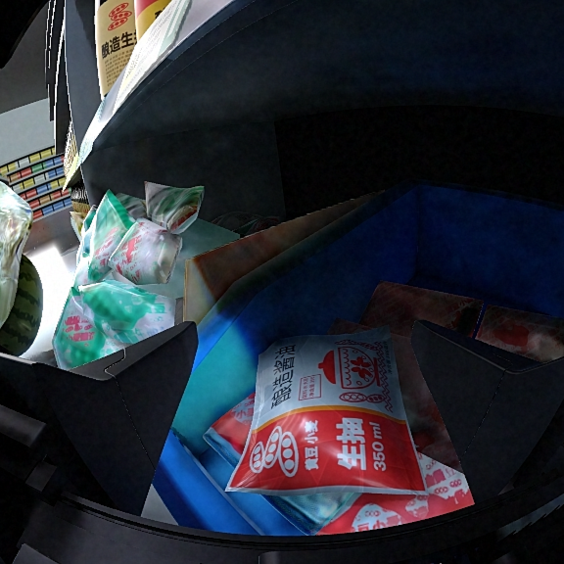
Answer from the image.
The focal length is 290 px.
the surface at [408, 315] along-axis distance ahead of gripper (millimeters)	153
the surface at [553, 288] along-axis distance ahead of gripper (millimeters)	156
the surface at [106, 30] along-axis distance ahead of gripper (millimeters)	176
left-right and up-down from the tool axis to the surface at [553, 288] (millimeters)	351 right, then 39 down
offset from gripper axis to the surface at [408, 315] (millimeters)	117 right, then 67 down
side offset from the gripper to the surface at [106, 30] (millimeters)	211 left
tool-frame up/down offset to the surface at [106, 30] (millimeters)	260 up
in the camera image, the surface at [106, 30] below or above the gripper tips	above
